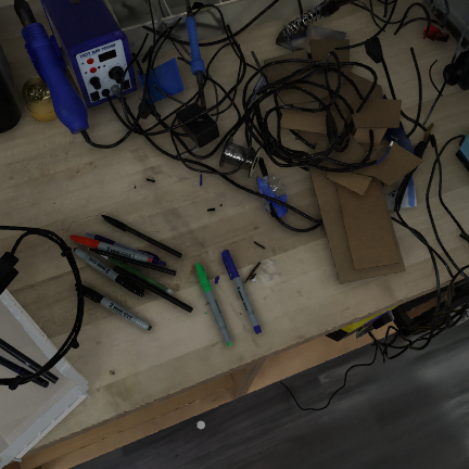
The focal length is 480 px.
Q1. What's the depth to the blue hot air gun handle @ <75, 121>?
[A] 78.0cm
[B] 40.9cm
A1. A

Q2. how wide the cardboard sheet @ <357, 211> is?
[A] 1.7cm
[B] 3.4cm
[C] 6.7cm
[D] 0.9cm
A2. C

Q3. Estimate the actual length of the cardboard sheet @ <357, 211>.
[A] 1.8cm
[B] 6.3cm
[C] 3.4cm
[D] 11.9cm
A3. D

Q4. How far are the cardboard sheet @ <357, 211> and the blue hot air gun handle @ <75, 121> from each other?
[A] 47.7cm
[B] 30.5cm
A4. A

